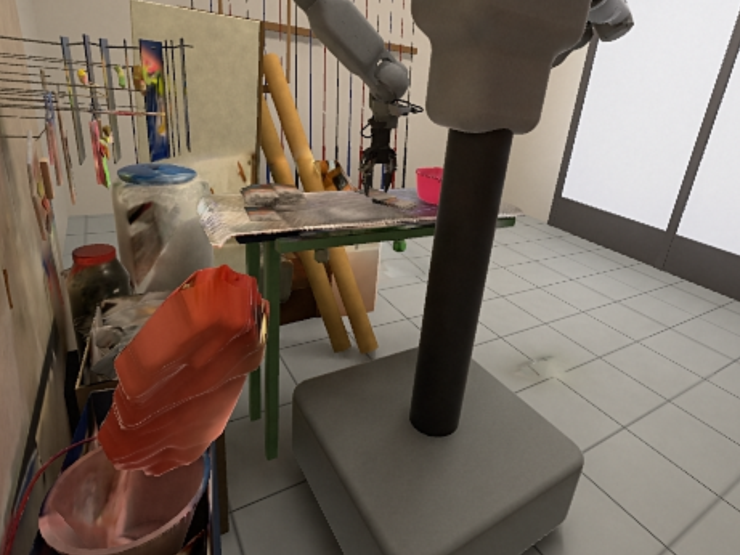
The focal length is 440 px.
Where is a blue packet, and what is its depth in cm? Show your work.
Position in the image: (146, 56)
Endpoints: (150, 40), (161, 160)
Span in pixels = √((161 - 150)² + (160 - 40)²) = 121 px
Real span ≈ 22.4 cm
Distance = focal length · real span / span in pixels = 440 · 22.4 / 121 = 81.5 cm
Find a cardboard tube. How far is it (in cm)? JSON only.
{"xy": [286, 101], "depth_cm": 173.8}
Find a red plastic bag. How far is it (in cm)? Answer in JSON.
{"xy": [172, 376], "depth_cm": 51.5}
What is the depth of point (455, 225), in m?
0.891
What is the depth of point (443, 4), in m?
0.705
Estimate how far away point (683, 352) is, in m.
2.113
